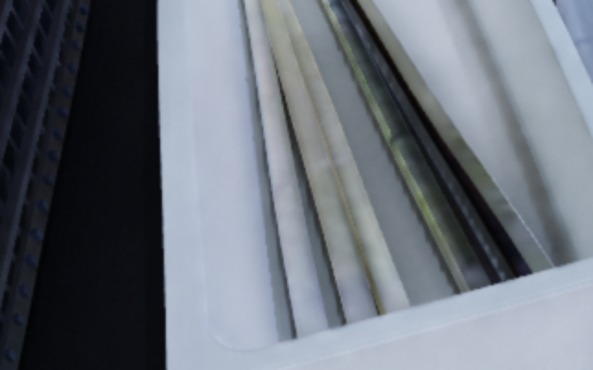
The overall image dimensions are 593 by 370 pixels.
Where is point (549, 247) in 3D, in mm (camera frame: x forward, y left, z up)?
(223, -64, -16)

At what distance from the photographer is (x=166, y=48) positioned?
0.244 meters

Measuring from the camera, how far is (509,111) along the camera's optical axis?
253 mm

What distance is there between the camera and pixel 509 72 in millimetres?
253

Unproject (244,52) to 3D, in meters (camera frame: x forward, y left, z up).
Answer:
(0.297, 0.017, 0.044)

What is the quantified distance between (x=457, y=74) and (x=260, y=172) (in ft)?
0.219

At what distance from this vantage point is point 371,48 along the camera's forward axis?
286 millimetres

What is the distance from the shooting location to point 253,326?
8.43 inches

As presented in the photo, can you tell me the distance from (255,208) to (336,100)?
0.047 meters

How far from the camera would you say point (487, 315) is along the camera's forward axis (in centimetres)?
17.2

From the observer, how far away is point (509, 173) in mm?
241

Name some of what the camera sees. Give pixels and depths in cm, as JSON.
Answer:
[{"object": "long thin utensil", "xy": [485, 177], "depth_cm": 23.3}]

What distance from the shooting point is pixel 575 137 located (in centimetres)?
20.1

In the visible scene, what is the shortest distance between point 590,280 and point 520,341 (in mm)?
20
